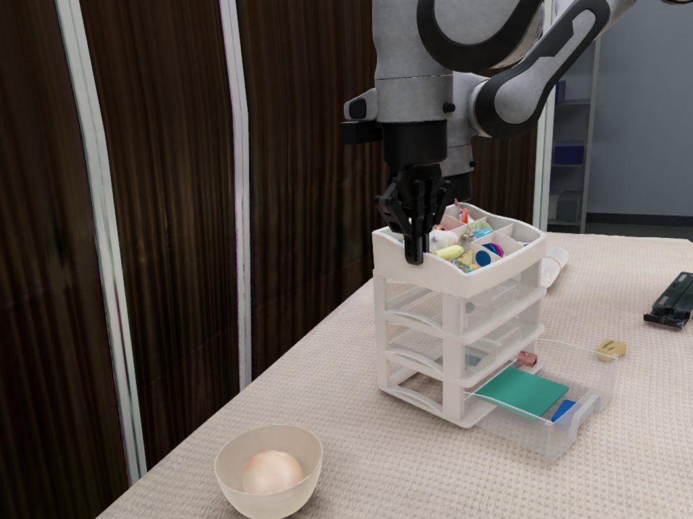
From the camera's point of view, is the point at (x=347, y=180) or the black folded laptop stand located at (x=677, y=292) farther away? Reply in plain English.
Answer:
I'd go with the point at (x=347, y=180).
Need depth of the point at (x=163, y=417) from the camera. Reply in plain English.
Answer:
It's about 1.292 meters away.
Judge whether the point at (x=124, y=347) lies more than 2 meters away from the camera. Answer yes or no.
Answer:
no
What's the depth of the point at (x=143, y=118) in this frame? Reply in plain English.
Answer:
Estimated at 1.095 meters.
